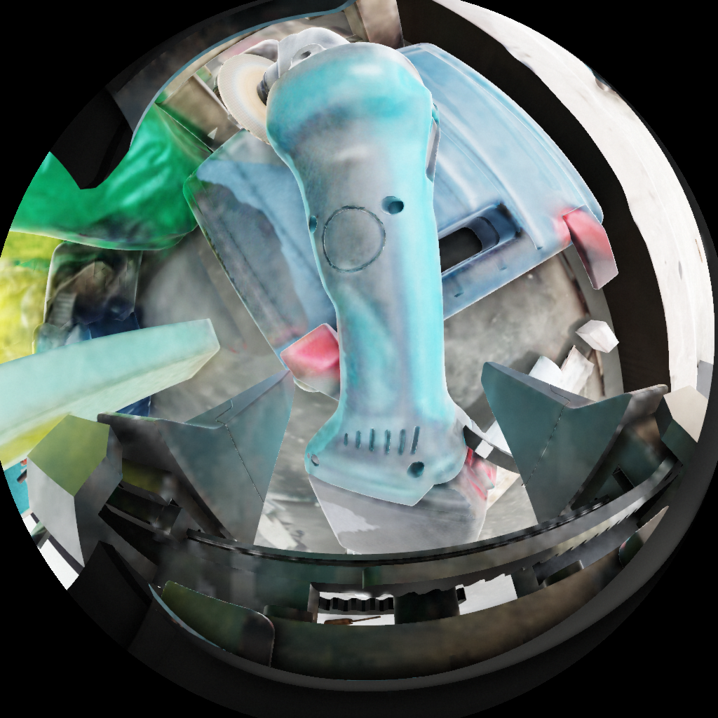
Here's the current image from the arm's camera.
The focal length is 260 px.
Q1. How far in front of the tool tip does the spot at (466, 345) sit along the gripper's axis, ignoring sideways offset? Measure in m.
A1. 0.115

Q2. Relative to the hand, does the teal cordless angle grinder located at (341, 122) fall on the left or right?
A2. left

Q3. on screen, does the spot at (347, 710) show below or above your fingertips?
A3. below

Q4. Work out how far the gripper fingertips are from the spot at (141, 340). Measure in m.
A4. 0.206

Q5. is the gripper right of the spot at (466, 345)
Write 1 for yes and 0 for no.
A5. 0

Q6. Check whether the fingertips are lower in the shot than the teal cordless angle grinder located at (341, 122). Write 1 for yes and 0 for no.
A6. 1

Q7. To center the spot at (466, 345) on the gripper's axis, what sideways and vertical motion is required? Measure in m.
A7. right 0.086 and down 0.031

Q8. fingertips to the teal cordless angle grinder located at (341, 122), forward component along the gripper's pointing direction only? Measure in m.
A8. 0.009

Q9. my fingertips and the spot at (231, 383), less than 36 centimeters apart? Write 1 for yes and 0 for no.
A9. 1

